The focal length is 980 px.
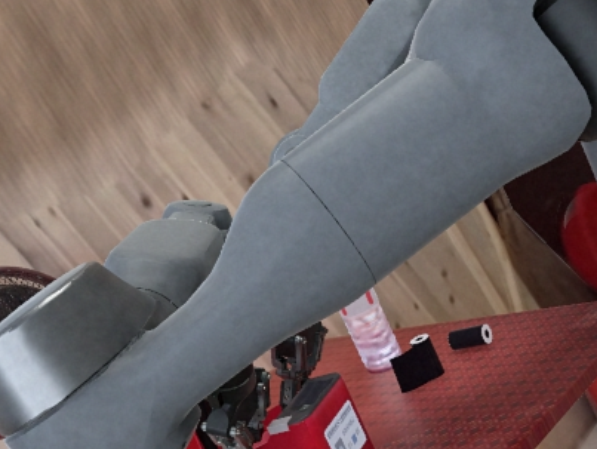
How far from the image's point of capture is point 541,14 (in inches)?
20.54

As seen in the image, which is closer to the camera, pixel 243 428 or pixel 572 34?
pixel 572 34

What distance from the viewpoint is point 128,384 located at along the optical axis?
490mm

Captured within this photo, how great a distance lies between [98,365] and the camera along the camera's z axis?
0.493 metres

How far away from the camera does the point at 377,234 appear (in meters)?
0.508

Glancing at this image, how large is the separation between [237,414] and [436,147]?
1.762 feet

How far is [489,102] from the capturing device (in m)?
0.508

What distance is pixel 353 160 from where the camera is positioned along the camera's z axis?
508 mm

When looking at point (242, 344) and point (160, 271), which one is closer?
point (242, 344)

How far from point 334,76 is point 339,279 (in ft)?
1.983

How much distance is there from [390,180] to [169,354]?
143mm

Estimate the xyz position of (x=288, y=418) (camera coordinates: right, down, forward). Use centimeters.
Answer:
(-1.1, 20.2, 102.3)

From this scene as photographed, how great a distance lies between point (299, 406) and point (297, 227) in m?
0.577

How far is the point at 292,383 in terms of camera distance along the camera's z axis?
1123 mm

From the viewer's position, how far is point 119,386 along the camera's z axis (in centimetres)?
49.0

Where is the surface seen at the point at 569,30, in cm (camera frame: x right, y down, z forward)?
(14.4, -10.3, 51.6)

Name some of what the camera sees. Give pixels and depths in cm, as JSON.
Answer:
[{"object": "black roll", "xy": [418, 372], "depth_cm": 137.3}]

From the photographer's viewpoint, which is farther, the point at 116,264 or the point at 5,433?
the point at 116,264
